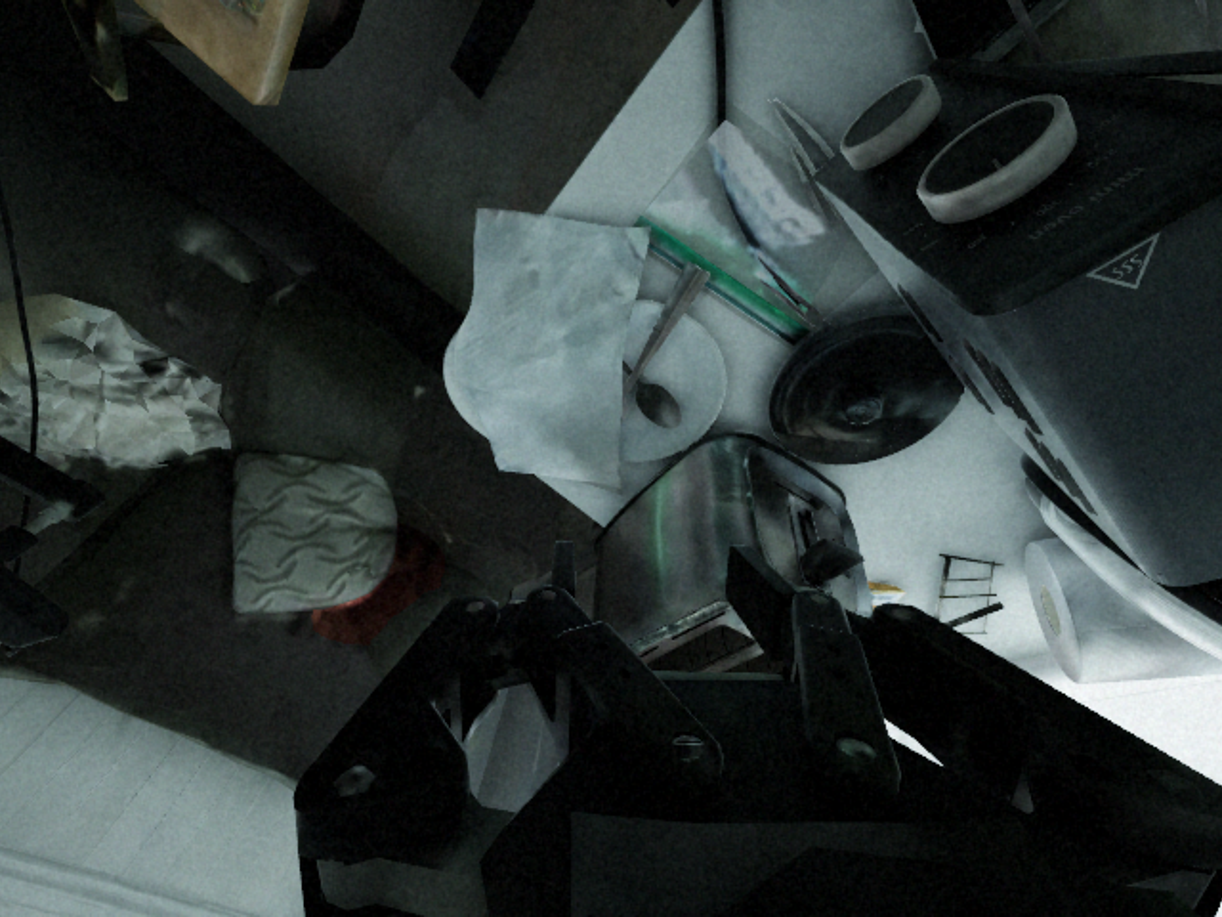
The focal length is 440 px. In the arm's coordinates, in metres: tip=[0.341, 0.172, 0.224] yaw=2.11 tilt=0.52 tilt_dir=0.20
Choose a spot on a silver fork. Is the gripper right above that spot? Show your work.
Silver fork: at (694, 274)
Going straight down, the gripper lands at: (665, 316)
Gap right in the image ≈ 0.017 m
Gap up in the image ≈ 0.034 m
Image right, in the arm's axes = (cos(yaw), sin(yaw)) = (cos(2.11), sin(2.11)) = (-0.513, 0.858)
Image up, in the arm's axes = (-sin(yaw), cos(yaw)) = (-0.858, -0.513)
Move = gap right × image right + gap up × image up = 0.017 × (-0.513, 0.858) + 0.034 × (-0.858, -0.513) = (-0.038, -0.003) m
Target = tip + move = (0.341, 0.172) + (-0.038, -0.003) = (0.303, 0.169) m
Distance to move = √((-0.038)² + (-0.003)²) = 0.038 m
Lined up (within 0.02 m)? 0.038 ≥ 0.02, so no
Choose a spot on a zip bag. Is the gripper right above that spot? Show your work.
Zip bag: at (795, 241)
Going straight down, the gripper lands at: (665, 316)
Gap right in the image ≈ 0.083 m
Gap up in the image ≈ 0.061 m
Image right, in the arm's axes = (cos(yaw), sin(yaw)) = (cos(2.11), sin(2.11)) = (-0.513, 0.858)
Image up, in the arm's axes = (-sin(yaw), cos(yaw)) = (-0.858, -0.513)
Move = gap right × image right + gap up × image up = 0.083 × (-0.513, 0.858) + 0.061 × (-0.858, -0.513) = (-0.095, 0.040) m
Target = tip + move = (0.341, 0.172) + (-0.095, 0.040) = (0.246, 0.212) m
Distance to move = √((-0.095)² + 0.040²) = 0.103 m
Lined up (within 0.02 m)? 0.103 ≥ 0.02, so no
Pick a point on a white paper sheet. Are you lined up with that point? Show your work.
White paper sheet: at (547, 331)
Going straight down, the gripper lands at: (665, 316)
Gap right in the image ≈ -0.096 m
Gap up in the image ≈ -0.020 m
Image right, in the arm's axes = (cos(yaw), sin(yaw)) = (cos(2.11), sin(2.11)) = (-0.513, 0.858)
Image up, in the arm's axes = (-sin(yaw), cos(yaw)) = (-0.858, -0.513)
Move = gap right × image right + gap up × image up = -0.096 × (-0.513, 0.858) + (-0.020) × (-0.858, -0.513) = (0.066, -0.072) m
Target = tip + move = (0.341, 0.172) + (0.066, -0.072) = (0.407, 0.100) m
Distance to move = √(0.066² + (-0.072)²) = 0.098 m
Lined up (within 0.02 m)? 0.098 ≥ 0.02, so no
